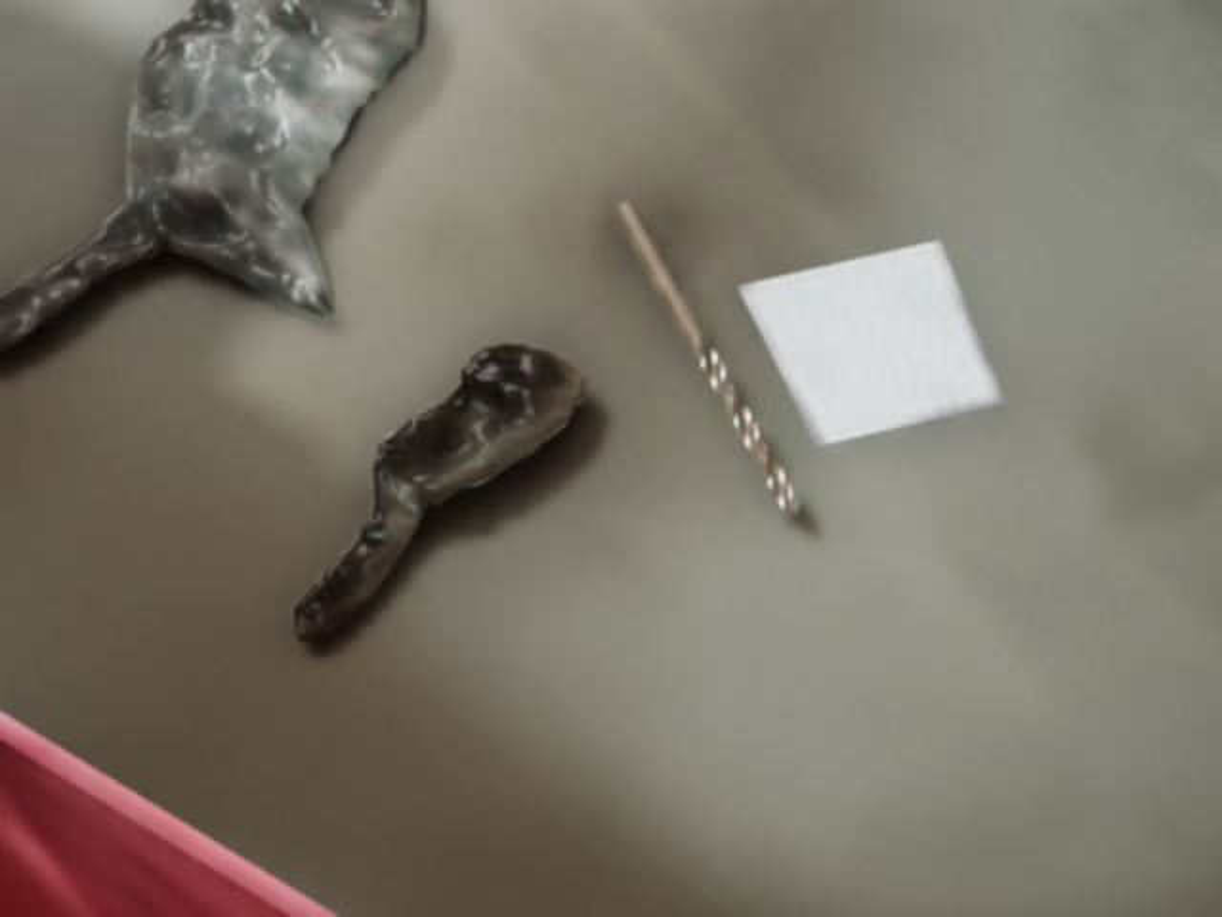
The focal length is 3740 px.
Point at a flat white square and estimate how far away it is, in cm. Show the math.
Pixel: (923, 352)
Edges: (777, 366), (973, 321)
Apparent span = sqrt((973 - 777)**2 + (366 - 321)**2) = 201 px
Real span ~ 3.1 cm
Distance from the camera = focal length * real span / apparent span = 3740 * 3.1 / 201 = 57.7 cm
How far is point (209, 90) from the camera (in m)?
0.56
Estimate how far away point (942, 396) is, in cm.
55.7
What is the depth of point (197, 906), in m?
0.34
